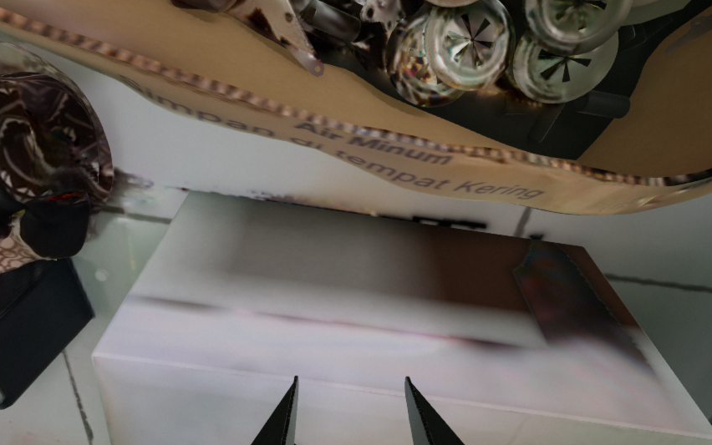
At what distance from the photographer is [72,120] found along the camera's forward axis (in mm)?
200

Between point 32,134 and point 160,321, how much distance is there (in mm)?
111

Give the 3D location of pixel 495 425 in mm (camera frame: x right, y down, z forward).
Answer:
(52, 77, 173)

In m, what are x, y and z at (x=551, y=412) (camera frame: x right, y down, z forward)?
(0.071, 0.070, 0.168)

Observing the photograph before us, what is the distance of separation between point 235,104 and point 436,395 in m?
0.125

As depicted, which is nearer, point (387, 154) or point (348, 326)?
point (387, 154)

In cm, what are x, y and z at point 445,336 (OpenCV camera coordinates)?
(3.7, 4.8, 19.0)

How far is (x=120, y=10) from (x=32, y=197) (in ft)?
0.353

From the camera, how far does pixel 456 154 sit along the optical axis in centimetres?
11.6

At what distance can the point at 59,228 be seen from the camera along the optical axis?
229mm

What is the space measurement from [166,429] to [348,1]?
190mm

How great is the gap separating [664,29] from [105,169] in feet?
0.893

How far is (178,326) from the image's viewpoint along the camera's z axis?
0.168 m

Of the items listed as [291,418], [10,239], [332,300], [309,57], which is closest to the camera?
[291,418]

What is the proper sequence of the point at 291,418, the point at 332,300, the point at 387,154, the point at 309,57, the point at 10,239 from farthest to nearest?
the point at 10,239 > the point at 332,300 > the point at 309,57 > the point at 387,154 > the point at 291,418

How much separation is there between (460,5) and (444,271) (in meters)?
0.123

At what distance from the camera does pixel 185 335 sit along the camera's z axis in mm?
165

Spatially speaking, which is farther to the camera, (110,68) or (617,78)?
(617,78)

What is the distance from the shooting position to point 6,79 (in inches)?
7.22

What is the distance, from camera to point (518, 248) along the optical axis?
0.835 feet

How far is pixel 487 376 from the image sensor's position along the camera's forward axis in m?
0.176

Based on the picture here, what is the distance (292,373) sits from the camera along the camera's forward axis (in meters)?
0.161

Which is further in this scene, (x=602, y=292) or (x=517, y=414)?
(x=602, y=292)
